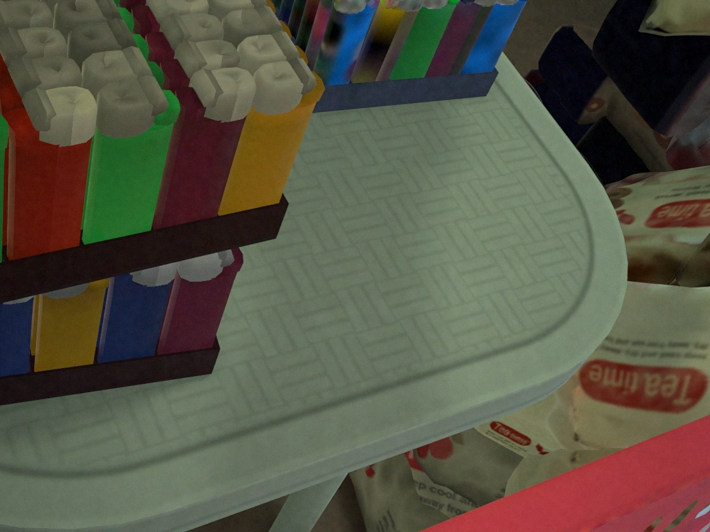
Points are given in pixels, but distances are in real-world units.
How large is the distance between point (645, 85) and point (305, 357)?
23.28 inches

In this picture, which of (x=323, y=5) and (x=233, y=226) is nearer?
(x=233, y=226)

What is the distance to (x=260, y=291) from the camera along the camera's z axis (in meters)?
0.452

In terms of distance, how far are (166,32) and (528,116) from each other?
33.9cm

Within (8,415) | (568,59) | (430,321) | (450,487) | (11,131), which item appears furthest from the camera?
(568,59)

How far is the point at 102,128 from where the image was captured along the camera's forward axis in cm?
27.7

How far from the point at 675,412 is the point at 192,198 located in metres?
0.493

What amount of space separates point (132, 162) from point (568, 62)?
2.979ft

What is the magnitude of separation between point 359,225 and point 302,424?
0.123m

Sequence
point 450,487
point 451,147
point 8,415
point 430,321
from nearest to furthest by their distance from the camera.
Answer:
1. point 8,415
2. point 430,321
3. point 451,147
4. point 450,487

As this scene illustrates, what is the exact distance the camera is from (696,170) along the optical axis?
0.841 m

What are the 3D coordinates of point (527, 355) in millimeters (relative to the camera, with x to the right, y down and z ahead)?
(85, 44, 476)

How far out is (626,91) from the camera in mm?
929

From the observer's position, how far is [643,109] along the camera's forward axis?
916 millimetres

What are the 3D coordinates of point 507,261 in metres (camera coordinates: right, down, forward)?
(0.081, -0.002, 0.511)

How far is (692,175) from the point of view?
2.735 feet

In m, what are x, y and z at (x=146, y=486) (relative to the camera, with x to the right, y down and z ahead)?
(-0.082, 0.086, 0.378)

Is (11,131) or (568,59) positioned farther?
(568,59)

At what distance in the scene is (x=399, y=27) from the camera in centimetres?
51.1

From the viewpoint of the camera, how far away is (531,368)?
1.546ft

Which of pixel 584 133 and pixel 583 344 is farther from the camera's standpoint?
pixel 584 133

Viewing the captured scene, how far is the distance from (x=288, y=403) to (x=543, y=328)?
14.6cm

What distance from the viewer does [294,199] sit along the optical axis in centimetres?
49.4
